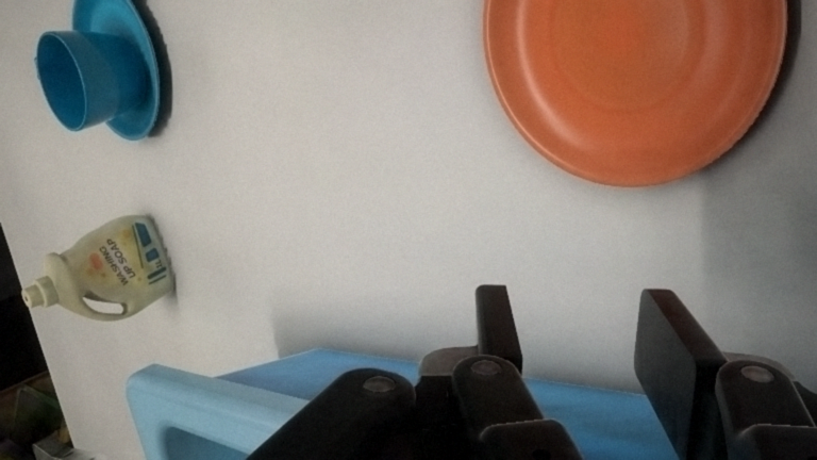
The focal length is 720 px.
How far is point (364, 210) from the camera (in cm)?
34.8
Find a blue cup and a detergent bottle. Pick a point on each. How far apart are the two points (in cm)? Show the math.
Blue cup: pixel (90, 79), depth ≈ 40.4 cm
Detergent bottle: pixel (106, 269), depth ≈ 47.0 cm
Gap in the image plane ≈ 11.2 cm
Depth gap = 47.0 − 40.4 = 6.6 cm
Distance = √(gap in the image plane² + depth gap²) = √(11.2² + 6.6²) = 13.0 cm
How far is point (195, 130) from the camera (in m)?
0.427
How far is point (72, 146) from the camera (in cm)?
54.9
